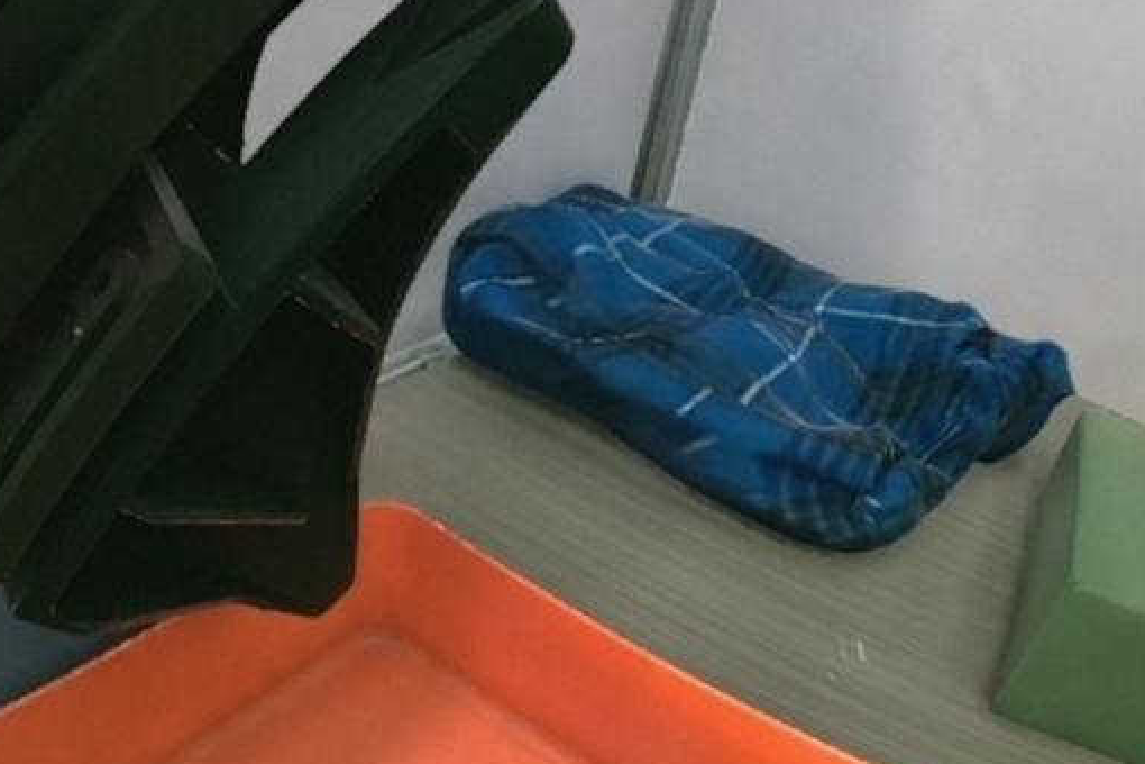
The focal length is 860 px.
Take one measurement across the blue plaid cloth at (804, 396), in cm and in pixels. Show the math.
Physical size ≈ 32.0 cm
Opposite edges: (445, 280), (999, 460)
Size in the image = sqrt((999 - 445)^2 + (460 - 280)^2) = 583 px
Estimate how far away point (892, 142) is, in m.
0.615
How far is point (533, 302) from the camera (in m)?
0.427
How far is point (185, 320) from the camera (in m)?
0.077
